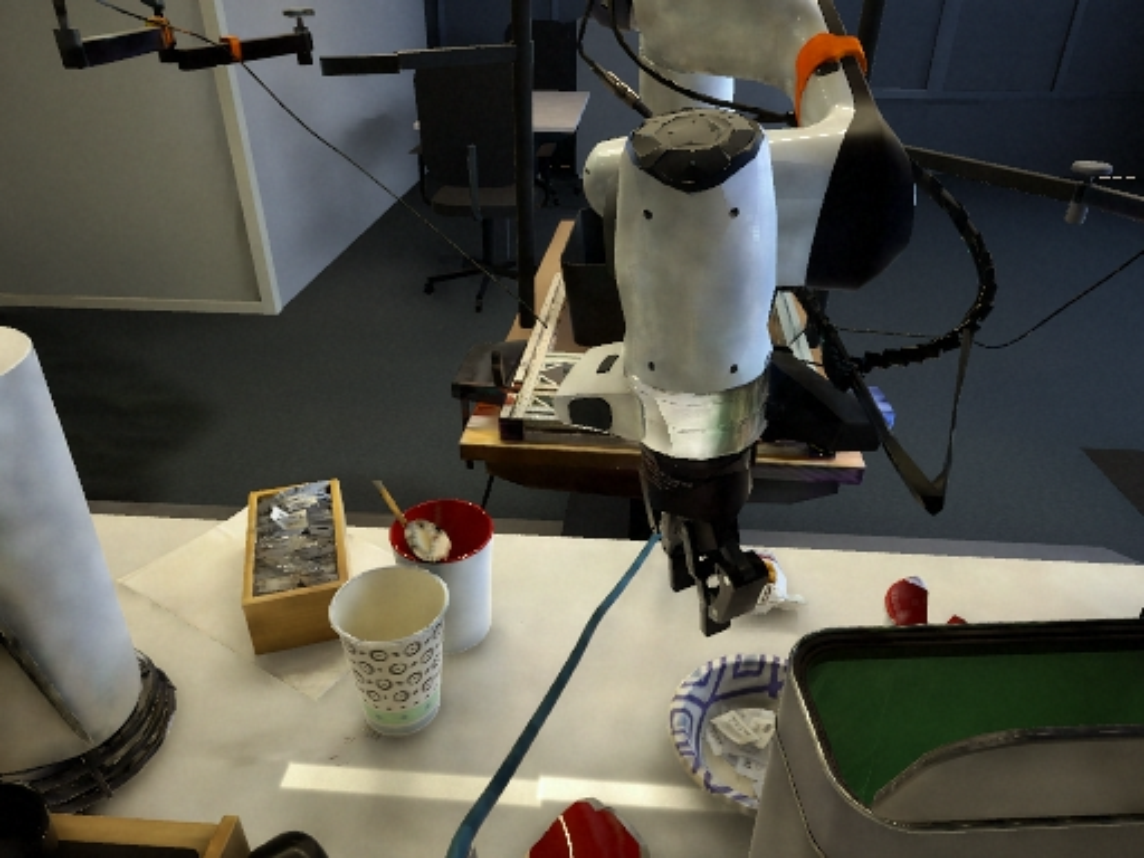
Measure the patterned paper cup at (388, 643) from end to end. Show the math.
True span ≈ 13.3 cm
Edges: (388, 565), (388, 735)
Span in pixels = 735 − 565 = 170 px
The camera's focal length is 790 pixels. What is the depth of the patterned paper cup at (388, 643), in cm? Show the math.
Distance = focal length × true span ÷ span in pixels = 790 × 13.3 ÷ 170 = 61.8 cm
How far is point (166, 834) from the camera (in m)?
0.355
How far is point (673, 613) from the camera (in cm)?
75.1
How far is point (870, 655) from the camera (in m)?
0.437
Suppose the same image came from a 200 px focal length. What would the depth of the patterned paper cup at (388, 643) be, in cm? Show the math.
Distance = focal length × true span ÷ span in pixels = 200 × 13.3 ÷ 170 = 15.6 cm
